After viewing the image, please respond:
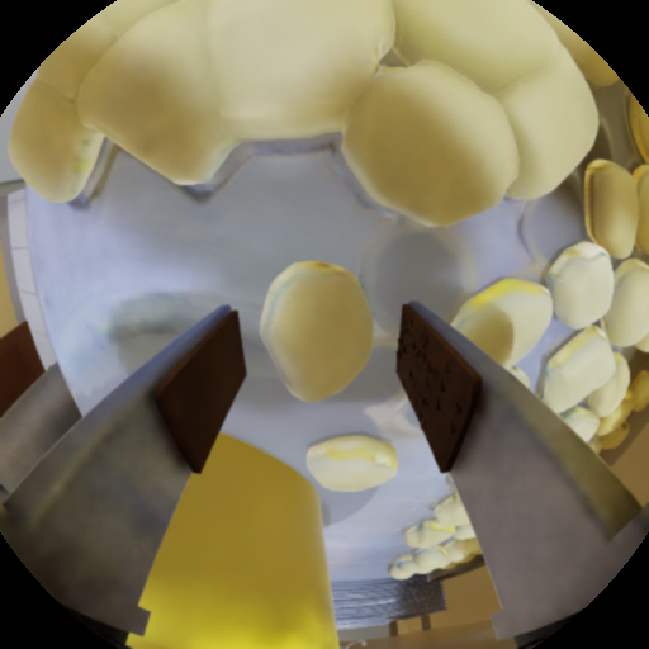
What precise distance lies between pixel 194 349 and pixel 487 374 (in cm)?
6.0

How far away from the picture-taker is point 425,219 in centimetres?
6.6

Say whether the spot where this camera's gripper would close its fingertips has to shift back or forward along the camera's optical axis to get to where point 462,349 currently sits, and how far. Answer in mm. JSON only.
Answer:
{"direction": "back", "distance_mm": 39}

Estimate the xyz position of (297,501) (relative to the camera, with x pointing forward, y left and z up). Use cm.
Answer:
(12.2, 1.5, -9.6)

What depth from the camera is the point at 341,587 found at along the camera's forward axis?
1.195 ft

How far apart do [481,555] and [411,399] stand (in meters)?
0.56

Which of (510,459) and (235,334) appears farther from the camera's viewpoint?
(235,334)

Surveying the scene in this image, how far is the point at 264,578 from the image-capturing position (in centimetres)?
6.9

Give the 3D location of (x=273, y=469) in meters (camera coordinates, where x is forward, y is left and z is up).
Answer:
(0.126, 0.028, -0.078)

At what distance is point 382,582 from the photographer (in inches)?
14.98

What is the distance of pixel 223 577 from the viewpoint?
6.0 centimetres

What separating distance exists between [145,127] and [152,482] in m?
0.08

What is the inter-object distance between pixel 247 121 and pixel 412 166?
0.04 m

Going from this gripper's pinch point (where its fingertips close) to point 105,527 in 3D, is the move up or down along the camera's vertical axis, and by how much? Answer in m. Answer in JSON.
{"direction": "down", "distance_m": 0.023}

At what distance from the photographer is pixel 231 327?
77mm

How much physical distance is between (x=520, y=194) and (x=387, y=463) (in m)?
0.12

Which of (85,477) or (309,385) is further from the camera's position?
(309,385)

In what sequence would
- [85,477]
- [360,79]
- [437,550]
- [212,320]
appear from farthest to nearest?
[437,550] > [212,320] > [360,79] > [85,477]

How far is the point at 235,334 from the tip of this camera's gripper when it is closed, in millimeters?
28

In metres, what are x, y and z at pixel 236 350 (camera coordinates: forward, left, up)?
(0.081, 0.028, -0.008)

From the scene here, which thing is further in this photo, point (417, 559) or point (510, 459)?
point (417, 559)

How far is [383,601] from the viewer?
0.34 m

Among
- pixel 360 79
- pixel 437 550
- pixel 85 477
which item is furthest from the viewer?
pixel 437 550

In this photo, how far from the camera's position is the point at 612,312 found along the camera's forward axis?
0.08 metres

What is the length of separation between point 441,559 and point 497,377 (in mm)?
380

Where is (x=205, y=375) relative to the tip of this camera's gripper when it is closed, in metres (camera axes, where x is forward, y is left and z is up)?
(-0.031, 0.027, -0.007)

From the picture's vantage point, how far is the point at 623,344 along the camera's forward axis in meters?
0.08
